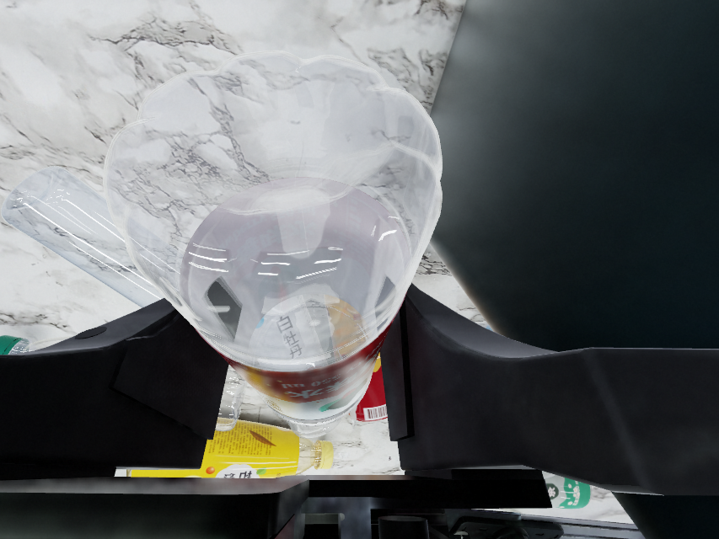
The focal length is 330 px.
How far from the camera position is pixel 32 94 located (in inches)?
9.15

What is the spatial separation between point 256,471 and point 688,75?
423 mm

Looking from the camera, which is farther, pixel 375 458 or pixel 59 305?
pixel 375 458

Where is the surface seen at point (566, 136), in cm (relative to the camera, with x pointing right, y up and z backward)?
(7.3, 4.7, -12.4)

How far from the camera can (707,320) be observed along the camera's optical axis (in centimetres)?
7.5

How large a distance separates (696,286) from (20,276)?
1.441 feet

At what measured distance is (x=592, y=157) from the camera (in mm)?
112

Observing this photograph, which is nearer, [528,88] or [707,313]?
[707,313]

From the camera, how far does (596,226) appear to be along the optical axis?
0.105 meters

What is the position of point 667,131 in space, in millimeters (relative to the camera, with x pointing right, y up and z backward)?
(77, 35, -91)

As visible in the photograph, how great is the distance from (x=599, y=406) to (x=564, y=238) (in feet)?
0.318

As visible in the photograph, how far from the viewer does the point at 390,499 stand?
0.225 ft

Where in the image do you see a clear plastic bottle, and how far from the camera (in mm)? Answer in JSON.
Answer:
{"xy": [216, 207], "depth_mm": 46}

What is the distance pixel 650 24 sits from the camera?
0.102 meters

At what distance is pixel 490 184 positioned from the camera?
168 millimetres

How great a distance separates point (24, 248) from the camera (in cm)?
27.4

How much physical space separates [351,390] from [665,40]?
0.138 m
